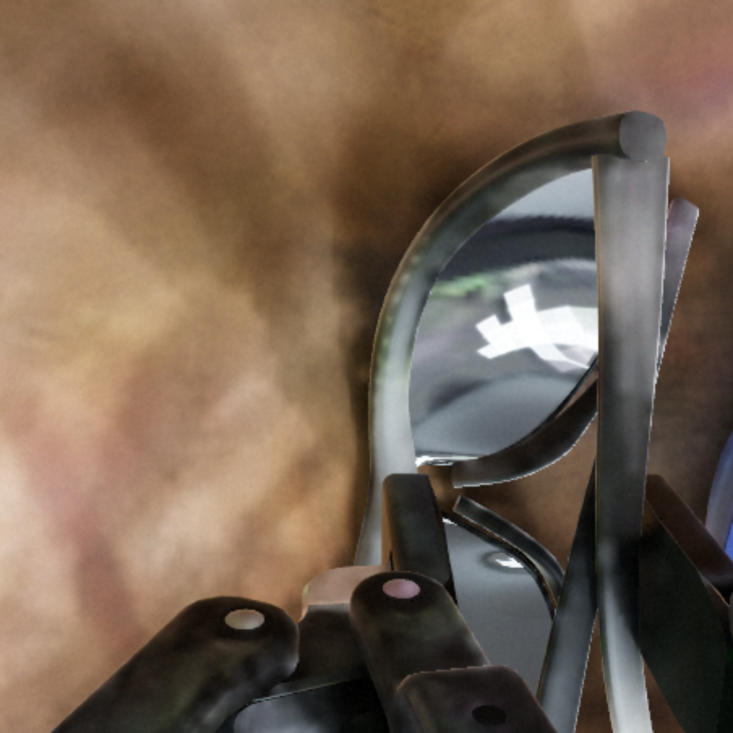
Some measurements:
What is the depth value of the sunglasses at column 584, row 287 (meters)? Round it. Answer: About 0.18 m
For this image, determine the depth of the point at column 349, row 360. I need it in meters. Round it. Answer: About 0.18 m
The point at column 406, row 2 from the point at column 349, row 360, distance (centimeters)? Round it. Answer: About 6 cm
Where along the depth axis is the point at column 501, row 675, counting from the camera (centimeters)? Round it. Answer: About 10 cm
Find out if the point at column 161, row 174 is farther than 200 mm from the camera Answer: No
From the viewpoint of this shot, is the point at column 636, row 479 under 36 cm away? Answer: Yes
